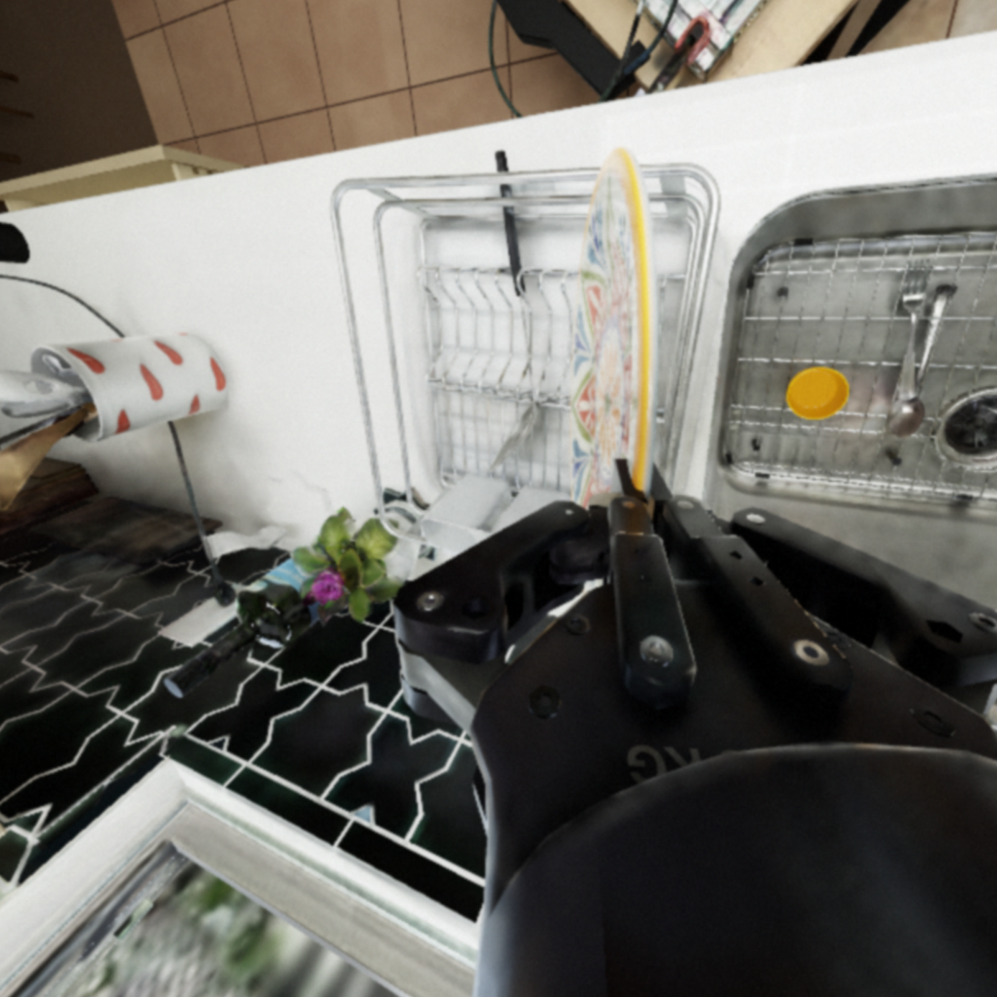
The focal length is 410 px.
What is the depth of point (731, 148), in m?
0.361
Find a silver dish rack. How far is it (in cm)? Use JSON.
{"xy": [377, 185], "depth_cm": 34.6}
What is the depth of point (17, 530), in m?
0.933
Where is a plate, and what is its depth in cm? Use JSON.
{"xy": [602, 296], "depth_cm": 27.9}
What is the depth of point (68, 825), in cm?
40.4
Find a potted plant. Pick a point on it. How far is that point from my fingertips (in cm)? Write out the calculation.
Where the fingertips would meet: pixel (633, 482), depth: about 16.8 cm
Potted plant: pixel (364, 570), depth: about 52.6 cm
Forward = object depth - fingertip depth = 52.6 - 16.8 = 35.8 cm
Right of the fingertips: about -28.0 cm
Down from the fingertips: about 14.7 cm
Distance = sqrt(forward^2 + right^2 + down^2) = sqrt(35.8^2 + (-28.0)^2 + 14.7^2) = 47.8 cm
